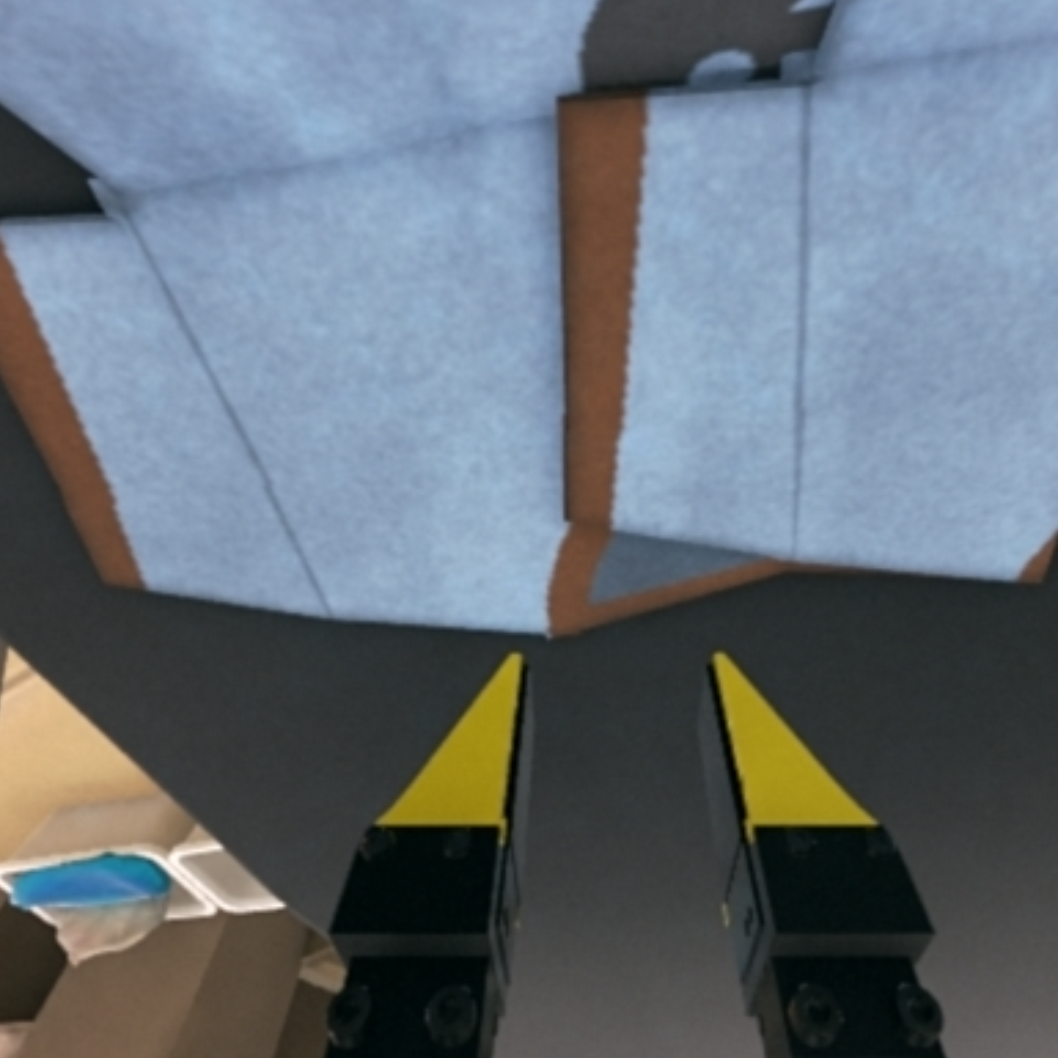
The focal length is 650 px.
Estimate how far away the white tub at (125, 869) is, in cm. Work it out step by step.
True size ~ 35.1 cm
Edge pixels: (79, 805), (124, 947)
Apparent size = sqrt((124 - 79)**2 + (947 - 805)**2) = 149 px
Distance = focal length * true size / apparent size = 650 * 35.1 / 149 = 153.1 cm
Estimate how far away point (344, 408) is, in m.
0.17
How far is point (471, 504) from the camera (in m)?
0.19
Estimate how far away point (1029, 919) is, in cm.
35.2
